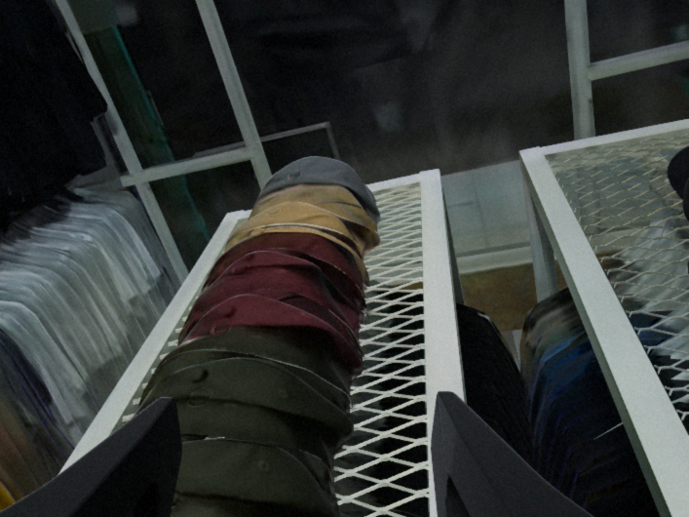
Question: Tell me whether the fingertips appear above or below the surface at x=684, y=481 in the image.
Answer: above

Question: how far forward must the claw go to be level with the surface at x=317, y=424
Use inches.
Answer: 10.2 inches

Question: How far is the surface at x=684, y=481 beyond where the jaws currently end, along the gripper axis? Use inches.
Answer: 7.8 inches

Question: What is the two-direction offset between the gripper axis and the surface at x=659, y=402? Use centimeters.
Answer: 25.8 centimeters right, 23.1 centimeters down

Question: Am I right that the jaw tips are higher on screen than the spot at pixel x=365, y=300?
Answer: nope

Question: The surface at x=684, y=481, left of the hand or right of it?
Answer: right

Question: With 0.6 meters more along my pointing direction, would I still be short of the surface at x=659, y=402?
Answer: nope

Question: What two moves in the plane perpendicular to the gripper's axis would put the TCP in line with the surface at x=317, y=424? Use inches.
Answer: 0.3 inches left, 10.0 inches down

